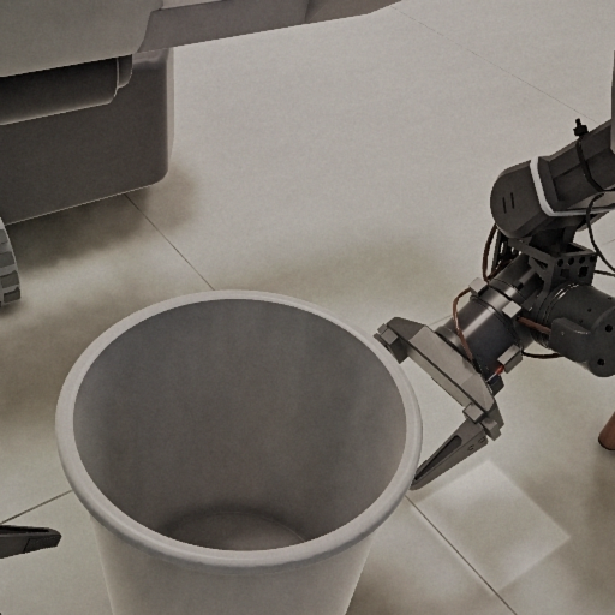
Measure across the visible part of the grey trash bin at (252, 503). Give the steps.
Actual size ≈ 21.9 cm
Edge pixels: (57, 452), (421, 452)
Size in the image = 421 - 57 = 364 px
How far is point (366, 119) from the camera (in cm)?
133.9
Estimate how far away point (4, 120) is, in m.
0.731
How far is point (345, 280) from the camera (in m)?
1.018
